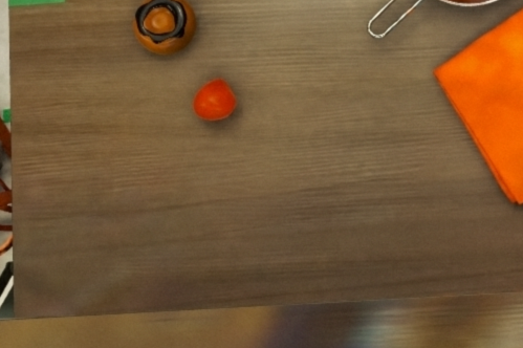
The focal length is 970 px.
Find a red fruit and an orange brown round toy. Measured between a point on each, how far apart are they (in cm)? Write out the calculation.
Red fruit: at (219, 106), depth ≈ 94.5 cm
Orange brown round toy: at (155, 26), depth ≈ 97.1 cm
Difference in the image plane ≈ 10.6 cm
Depth difference = 97.1 - 94.5 = 2.6 cm
Straight-line distance = √(difference in the image plane² + depth difference²) = √(10.6² + 2.6²) = 10.9 cm
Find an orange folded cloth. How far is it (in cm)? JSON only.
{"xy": [518, 80], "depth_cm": 95.1}
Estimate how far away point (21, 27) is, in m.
1.002
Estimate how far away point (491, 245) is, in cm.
95.3
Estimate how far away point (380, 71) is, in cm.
97.8
